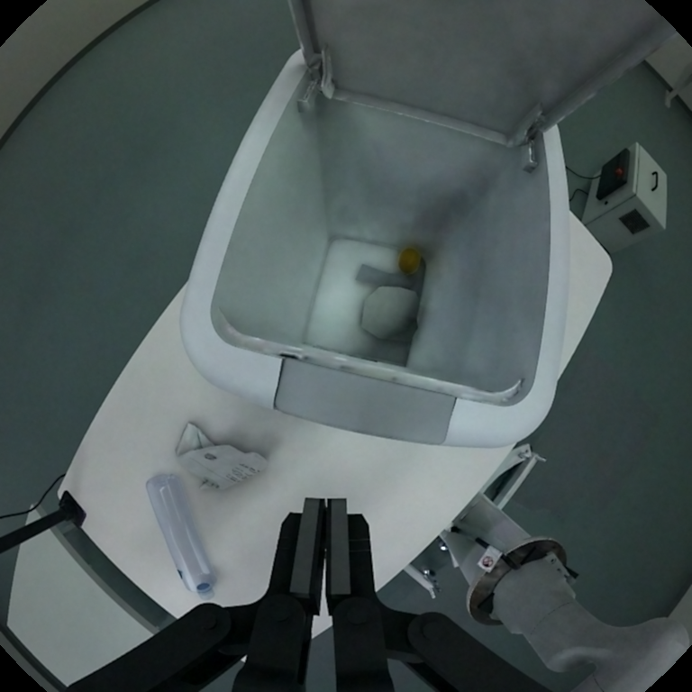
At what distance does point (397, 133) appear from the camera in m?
0.223

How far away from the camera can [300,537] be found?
8.2 cm

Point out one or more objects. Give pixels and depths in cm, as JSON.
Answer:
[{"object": "clear plastic bottle", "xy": [193, 571], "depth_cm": 38.4}, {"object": "control box", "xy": [620, 196], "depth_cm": 93.3}, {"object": "crumpled white wrapper", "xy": [205, 458], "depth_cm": 43.1}]

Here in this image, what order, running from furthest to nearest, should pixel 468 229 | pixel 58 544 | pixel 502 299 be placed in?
pixel 58 544 > pixel 468 229 > pixel 502 299

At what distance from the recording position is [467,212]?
0.293m

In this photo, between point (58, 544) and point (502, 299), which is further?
point (58, 544)

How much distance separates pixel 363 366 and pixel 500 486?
139.5 cm

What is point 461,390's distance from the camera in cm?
14.0

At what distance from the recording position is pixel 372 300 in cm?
44.3

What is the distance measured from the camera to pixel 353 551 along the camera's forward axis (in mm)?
81

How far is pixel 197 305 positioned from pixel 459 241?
279 millimetres

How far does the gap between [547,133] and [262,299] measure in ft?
0.747

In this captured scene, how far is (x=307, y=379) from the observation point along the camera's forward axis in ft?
0.429

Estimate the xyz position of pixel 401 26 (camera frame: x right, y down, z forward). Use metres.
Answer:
(0.028, -0.162, 0.099)

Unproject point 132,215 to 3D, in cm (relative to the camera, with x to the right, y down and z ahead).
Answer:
(-108.1, -66.0, 124.9)

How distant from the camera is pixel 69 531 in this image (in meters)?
0.649

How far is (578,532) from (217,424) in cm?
186.8

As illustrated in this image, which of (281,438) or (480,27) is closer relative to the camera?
(480,27)
